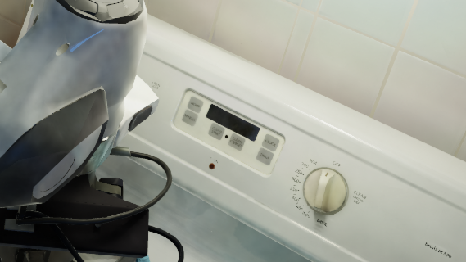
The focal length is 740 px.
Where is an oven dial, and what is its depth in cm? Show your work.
Location: (319, 189)
Edge pixels: (325, 169), (325, 212)
Size in pixels = 212 - 169 = 43 px
Real size ~ 5.0 cm
Depth = focal length * real size / size in pixels = 740 * 5.0 / 43 = 86.0 cm
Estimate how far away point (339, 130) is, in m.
0.869
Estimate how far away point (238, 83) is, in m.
0.920
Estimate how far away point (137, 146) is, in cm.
97.4
